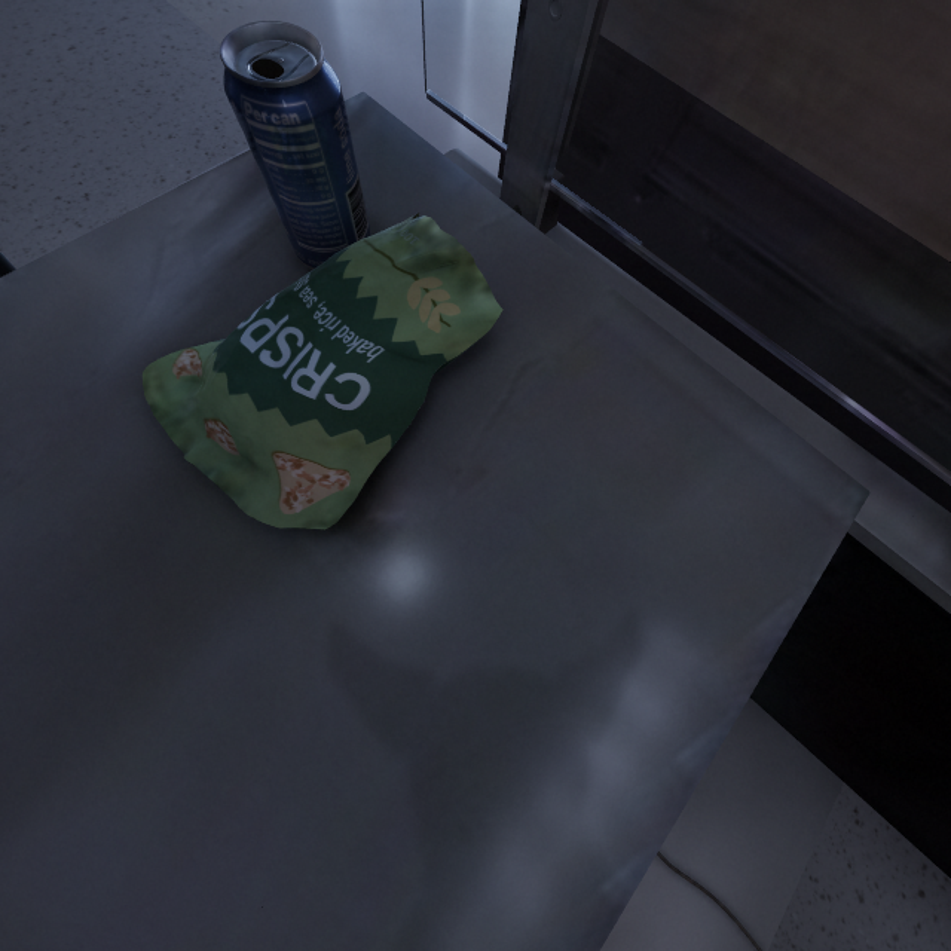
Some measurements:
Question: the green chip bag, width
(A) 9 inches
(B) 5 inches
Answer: B

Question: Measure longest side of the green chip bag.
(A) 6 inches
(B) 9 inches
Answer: B

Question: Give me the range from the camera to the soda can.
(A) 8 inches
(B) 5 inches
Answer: A

